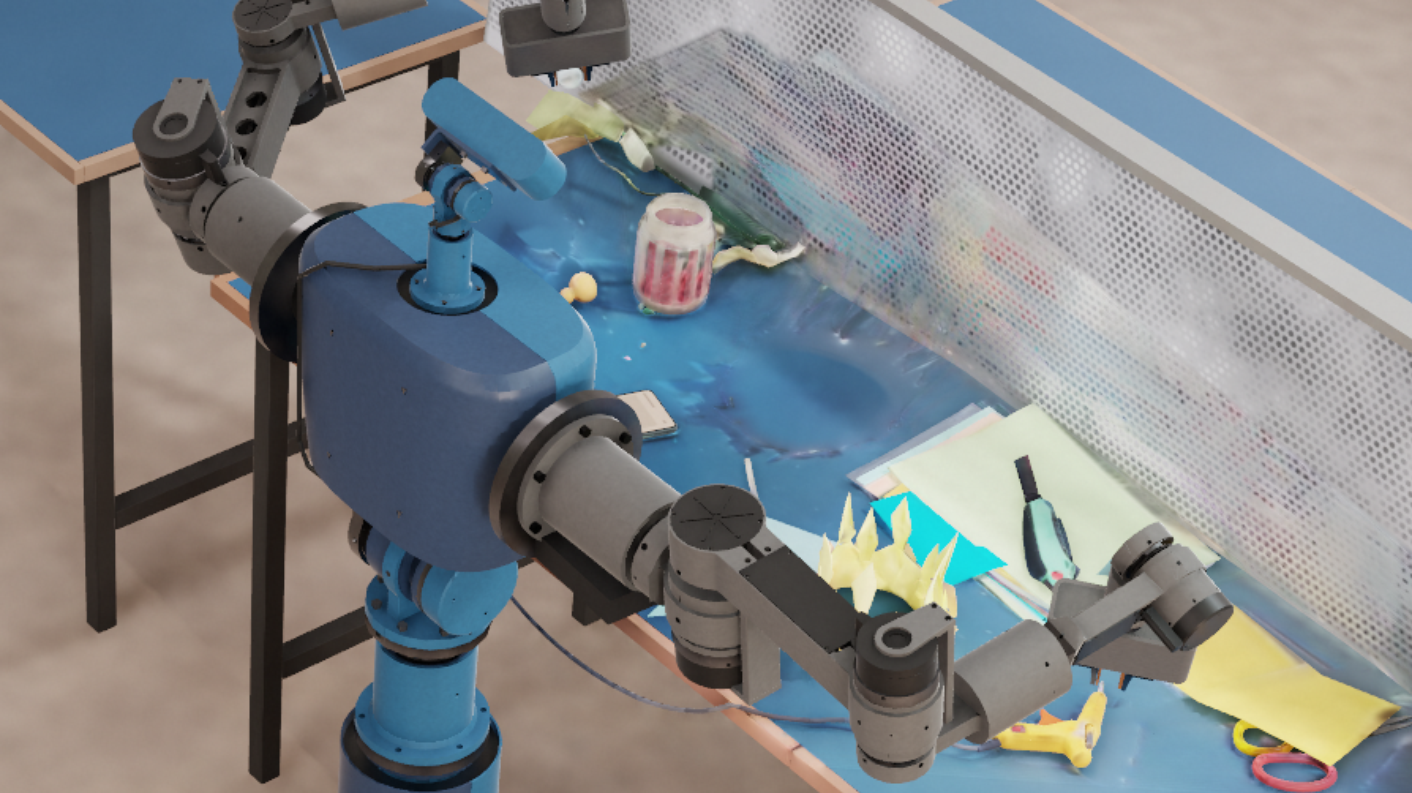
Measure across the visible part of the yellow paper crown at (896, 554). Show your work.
Physical size ≈ 13.1 cm
Edge pixels: (819, 550), (950, 557)
Size in pixels = sqrt((950 - 819)^2 + (557 - 550)^2) = 131 px
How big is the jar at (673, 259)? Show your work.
Physical size ≈ 13.8 cm
Edge pixels: (668, 314), (680, 192)
Size in pixels = sqrt((680 - 668)^2 + (314 - 192)^2) = 123 px
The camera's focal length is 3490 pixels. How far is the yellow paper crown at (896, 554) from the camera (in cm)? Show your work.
Distance from the camera = focal length * physical size / size in pixels = 3490 * 13.1 / 131 = 349.0 cm
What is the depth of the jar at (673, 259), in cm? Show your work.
Distance from the camera = focal length * physical size / size in pixels = 3490 * 13.8 / 123 = 391.6 cm
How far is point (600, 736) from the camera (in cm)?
452.2
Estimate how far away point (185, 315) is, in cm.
514.1
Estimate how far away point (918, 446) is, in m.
3.819
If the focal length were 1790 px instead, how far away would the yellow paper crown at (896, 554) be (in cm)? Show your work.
Distance from the camera = focal length * physical size / size in pixels = 1790 * 13.1 / 131 = 179.0 cm
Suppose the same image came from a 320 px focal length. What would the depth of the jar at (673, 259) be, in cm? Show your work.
Distance from the camera = focal length * physical size / size in pixels = 320 * 13.8 / 123 = 35.9 cm
